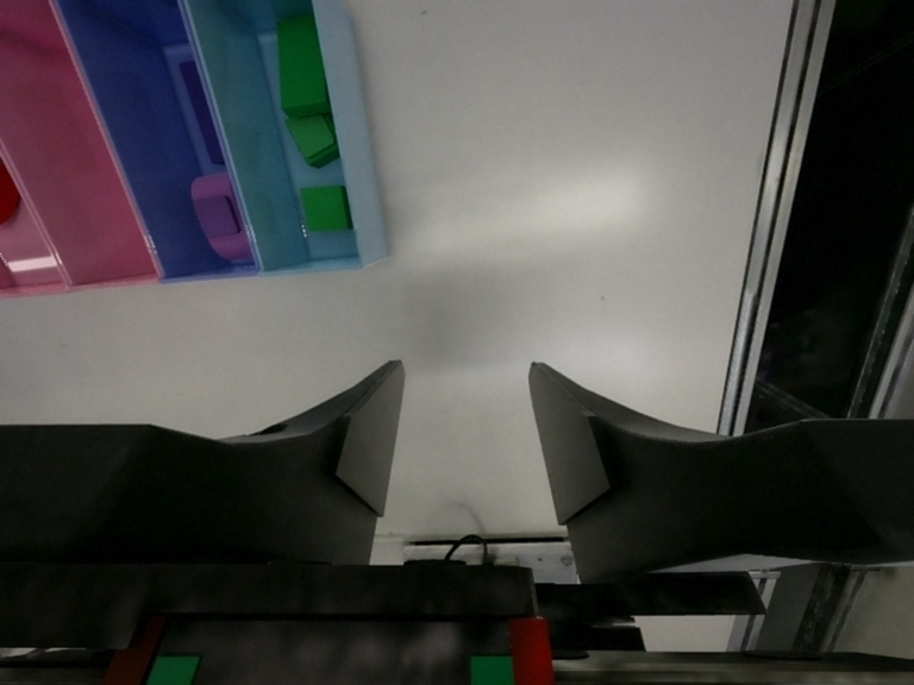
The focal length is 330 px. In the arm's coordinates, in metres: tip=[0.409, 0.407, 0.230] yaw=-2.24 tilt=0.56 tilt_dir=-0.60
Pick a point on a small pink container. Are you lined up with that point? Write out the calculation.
Small pink container: pixel (101, 234)
Going straight down, the gripper lands at: (471, 287)
Error right in the image ≈ -0.296 m
Error up in the image ≈ 0.055 m
Image right, in the arm's axes = (cos(yaw), sin(yaw)) = (cos(-2.24), sin(-2.24)) = (-0.620, -0.784)
Image up, in the arm's axes = (-sin(yaw), cos(yaw)) = (0.784, -0.620)
Move = error right · image right + error up · image up = -0.296 · (-0.620, -0.784) + 0.055 · (0.784, -0.620) = (0.227, 0.198) m
Target = tip + move = (0.409, 0.407) + (0.227, 0.198) = (0.636, 0.605) m
Length of the move = √(0.227² + 0.198²) = 0.301 m
Lined up (within 0.02 m)? 0.301 ≥ 0.02, so no
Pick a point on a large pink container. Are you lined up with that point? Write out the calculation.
Large pink container: pixel (30, 256)
Going straight down, the gripper lands at: (471, 287)
Error right in the image ≈ -0.415 m
Error up in the image ≈ 0.038 m
Image right, in the arm's axes = (cos(yaw), sin(yaw)) = (cos(-2.24), sin(-2.24)) = (-0.620, -0.784)
Image up, in the arm's axes = (-sin(yaw), cos(yaw)) = (0.784, -0.620)
Move = error right · image right + error up · image up = -0.415 · (-0.620, -0.784) + 0.038 · (0.784, -0.620) = (0.287, 0.302) m
Target = tip + move = (0.409, 0.407) + (0.287, 0.302) = (0.696, 0.709) m
Length of the move = √(0.287² + 0.302²) = 0.417 m
Lined up (within 0.02 m)? 0.417 ≥ 0.02, so no
